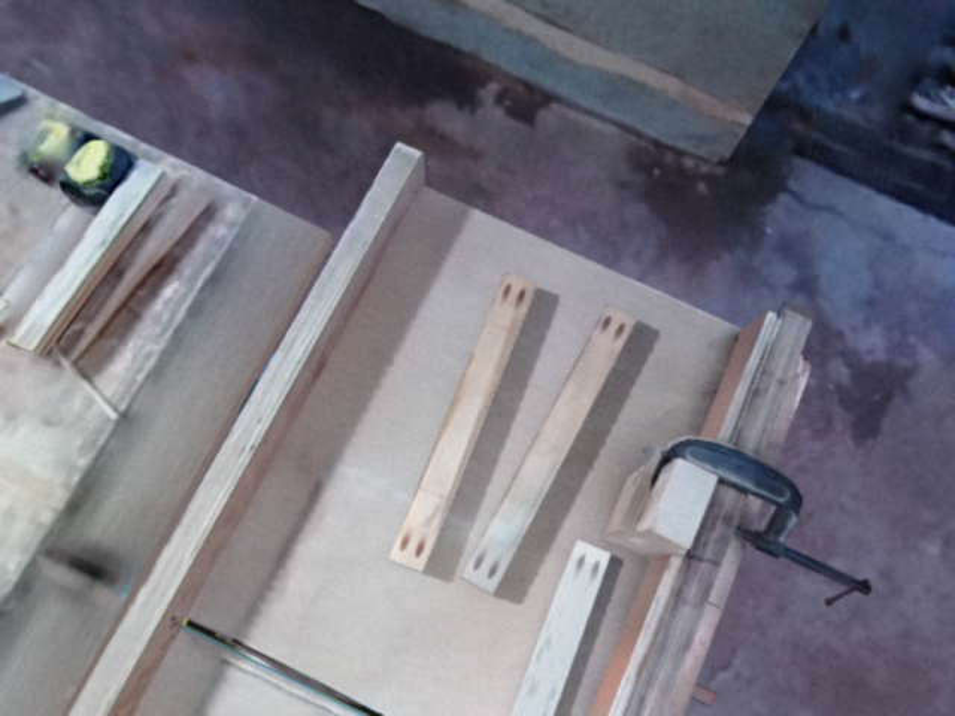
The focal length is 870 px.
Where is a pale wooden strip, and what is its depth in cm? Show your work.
Position in the image: (576, 606)
Endpoints: (543, 627), (580, 640)
Apparent size = sqrt((580 - 543)^2 + (640 - 627)^2) = 39 px
Actual size ≈ 4.6 cm
Distance from the camera = focal length * actual size / apparent size = 870 * 4.6 / 39 = 102.6 cm
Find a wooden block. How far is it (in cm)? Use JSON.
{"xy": [666, 509], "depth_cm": 90.2}
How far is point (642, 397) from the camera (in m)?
1.12
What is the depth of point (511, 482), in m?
1.04
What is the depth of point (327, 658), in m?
1.01
